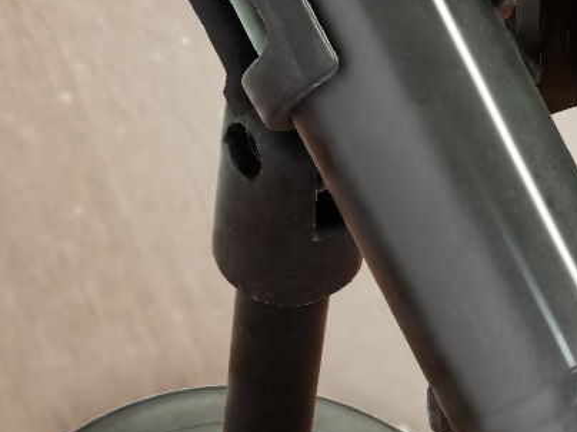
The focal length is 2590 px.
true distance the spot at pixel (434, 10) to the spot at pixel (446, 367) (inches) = 1.9
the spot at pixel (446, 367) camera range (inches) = 13.8
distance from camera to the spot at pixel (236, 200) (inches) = 16.0
